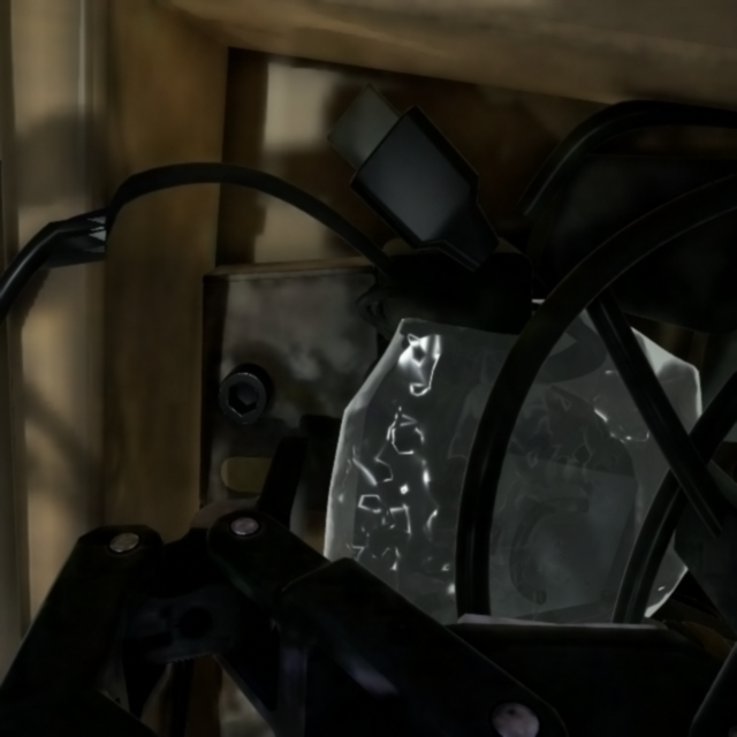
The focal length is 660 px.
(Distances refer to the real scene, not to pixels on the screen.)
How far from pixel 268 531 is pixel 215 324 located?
0.072 metres

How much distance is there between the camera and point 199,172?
0.357 ft

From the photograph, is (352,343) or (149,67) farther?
(352,343)

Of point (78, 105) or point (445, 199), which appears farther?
point (445, 199)

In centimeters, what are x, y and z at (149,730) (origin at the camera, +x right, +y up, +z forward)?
(-2.4, -4.0, 7.3)

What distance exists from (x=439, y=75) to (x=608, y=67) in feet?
0.182

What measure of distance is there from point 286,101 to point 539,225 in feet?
0.233

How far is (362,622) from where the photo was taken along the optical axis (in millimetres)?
84

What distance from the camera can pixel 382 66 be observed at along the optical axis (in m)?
0.156

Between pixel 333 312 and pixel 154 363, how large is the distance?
4.6 centimetres

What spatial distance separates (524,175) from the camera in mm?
170

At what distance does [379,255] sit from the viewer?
13.7cm

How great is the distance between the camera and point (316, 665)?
0.092m

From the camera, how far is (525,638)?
0.305 ft

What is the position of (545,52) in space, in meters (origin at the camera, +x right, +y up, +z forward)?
(0.029, 0.051, 0.106)

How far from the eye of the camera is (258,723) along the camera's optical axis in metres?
0.198
